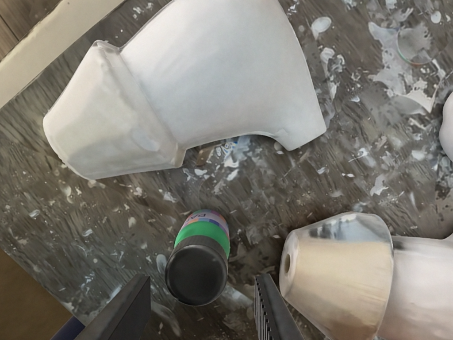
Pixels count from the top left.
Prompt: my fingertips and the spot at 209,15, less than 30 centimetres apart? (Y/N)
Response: Y

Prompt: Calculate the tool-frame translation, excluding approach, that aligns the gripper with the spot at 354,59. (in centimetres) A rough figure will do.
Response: The gripper should go 12 centimetres right and 15 centimetres up.

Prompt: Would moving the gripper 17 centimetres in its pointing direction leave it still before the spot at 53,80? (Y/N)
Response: N

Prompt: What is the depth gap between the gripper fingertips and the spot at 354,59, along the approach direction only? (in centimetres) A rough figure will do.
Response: 10 centimetres from the fingertips.

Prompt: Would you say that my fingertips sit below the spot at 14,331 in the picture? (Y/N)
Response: N.

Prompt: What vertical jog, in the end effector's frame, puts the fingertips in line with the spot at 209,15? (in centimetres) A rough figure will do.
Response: Move 14 centimetres up.

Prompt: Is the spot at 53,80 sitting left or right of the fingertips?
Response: Left for the spot at 53,80.

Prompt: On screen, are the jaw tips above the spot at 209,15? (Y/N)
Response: N.

